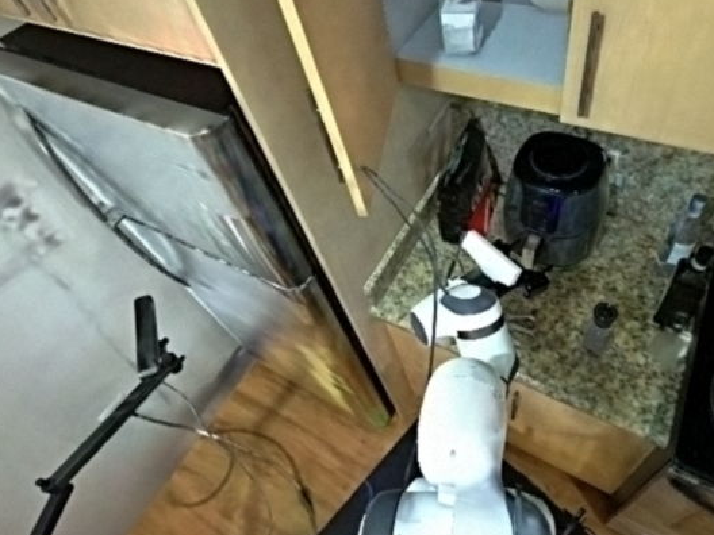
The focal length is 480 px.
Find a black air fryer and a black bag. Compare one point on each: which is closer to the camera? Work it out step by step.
Black air fryer: pixel (559, 177), depth ~ 122.2 cm
Black bag: pixel (455, 207), depth ~ 145.5 cm
Compare the depths: 122.2 < 145.5
Closer: black air fryer
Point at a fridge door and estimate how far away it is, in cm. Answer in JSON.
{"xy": [294, 333], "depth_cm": 143.2}
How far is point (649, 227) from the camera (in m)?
1.470
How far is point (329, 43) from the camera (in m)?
0.696
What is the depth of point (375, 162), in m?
0.941
